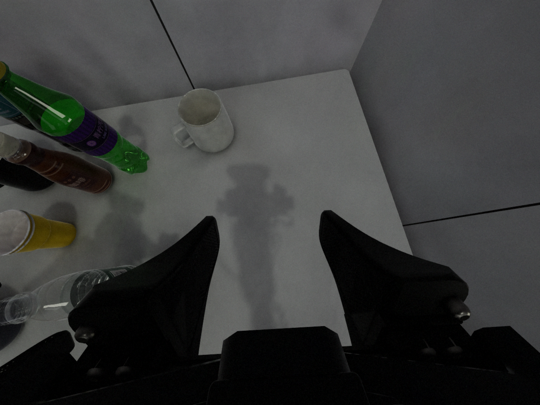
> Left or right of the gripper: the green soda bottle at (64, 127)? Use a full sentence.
Measured against the claw, the green soda bottle at (64, 127) lies left.
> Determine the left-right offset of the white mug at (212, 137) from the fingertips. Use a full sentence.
The side offset from the fingertips to the white mug at (212, 137) works out to 10.2 cm left.
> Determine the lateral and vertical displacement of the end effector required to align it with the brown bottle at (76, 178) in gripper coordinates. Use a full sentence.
In gripper coordinates, pointing the fingers straight at the brown bottle at (76, 178) calls for a shift of 33.6 cm left and 5.0 cm down.
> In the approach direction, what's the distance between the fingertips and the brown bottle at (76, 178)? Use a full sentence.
In the pointing direction, the distance still to close between the jaws and the brown bottle at (76, 178) is 22.4 cm.
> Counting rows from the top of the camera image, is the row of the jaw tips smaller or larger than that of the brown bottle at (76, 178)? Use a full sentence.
The row number is larger for the jaw tips.
